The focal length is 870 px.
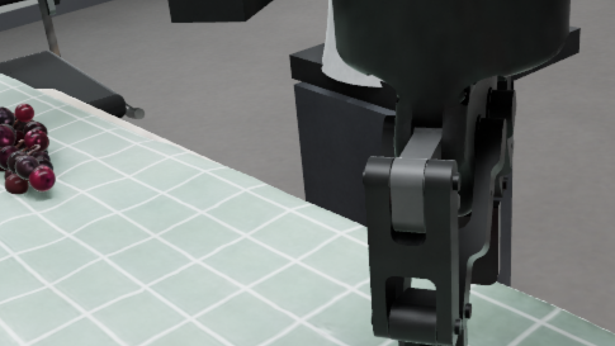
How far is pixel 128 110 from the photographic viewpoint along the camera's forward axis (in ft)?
5.161

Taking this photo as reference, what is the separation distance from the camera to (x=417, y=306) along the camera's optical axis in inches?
10.37

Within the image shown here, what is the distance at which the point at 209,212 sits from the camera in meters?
0.582

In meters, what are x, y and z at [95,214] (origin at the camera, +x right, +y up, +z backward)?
(-0.146, -0.029, -0.591)

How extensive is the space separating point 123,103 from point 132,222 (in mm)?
1006

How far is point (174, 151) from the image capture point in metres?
0.682

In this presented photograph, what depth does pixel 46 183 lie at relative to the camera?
615 millimetres

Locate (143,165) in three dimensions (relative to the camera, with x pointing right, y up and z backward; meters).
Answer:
(-0.126, 0.006, -0.662)

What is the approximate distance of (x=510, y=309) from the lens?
0.451m

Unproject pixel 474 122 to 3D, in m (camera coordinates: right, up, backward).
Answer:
(0.053, 0.016, -0.281)

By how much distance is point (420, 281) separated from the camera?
48.2 centimetres

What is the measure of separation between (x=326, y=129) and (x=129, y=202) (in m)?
0.241

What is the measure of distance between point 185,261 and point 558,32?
1.041 ft

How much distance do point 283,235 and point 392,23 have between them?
303mm

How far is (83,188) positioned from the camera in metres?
0.631

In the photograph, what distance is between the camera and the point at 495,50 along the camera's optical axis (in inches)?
10.03

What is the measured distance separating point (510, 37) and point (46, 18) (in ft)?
5.727
